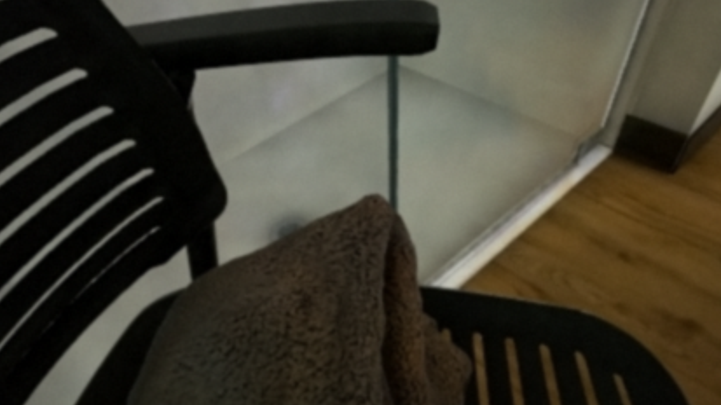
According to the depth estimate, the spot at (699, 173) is 51 inches from the camera.
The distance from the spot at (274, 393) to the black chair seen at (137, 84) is 8 inches.
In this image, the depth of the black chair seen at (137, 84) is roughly 12 inches.
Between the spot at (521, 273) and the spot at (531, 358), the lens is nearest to the spot at (531, 358).
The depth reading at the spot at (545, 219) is 47 inches.
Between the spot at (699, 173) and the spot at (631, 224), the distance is 10 inches.
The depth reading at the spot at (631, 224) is 46 inches.
